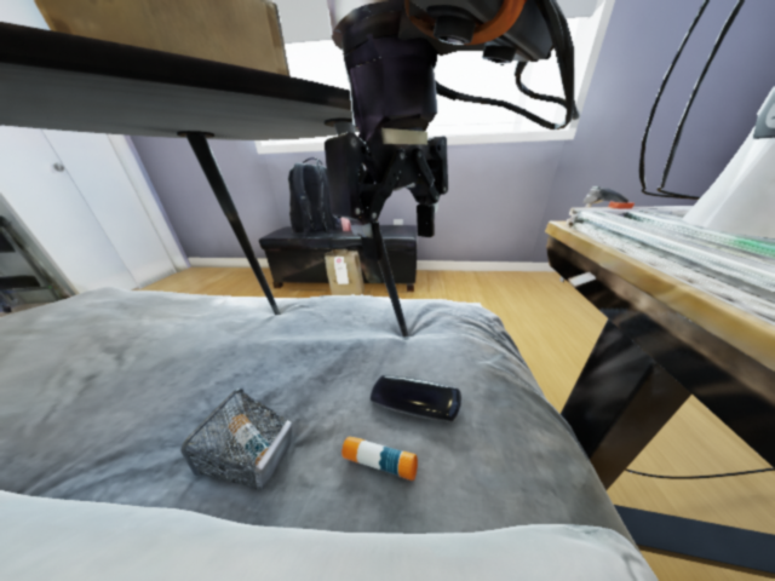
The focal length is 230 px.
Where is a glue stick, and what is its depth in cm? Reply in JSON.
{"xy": [403, 462], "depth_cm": 28.6}
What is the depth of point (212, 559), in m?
0.135
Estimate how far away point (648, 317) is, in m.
0.300
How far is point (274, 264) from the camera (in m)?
1.864
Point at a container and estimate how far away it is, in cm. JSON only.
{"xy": [277, 454], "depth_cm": 33.9}
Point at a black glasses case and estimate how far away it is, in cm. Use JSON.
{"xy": [437, 403], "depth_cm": 35.7}
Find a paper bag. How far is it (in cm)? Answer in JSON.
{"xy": [346, 263], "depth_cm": 156.6}
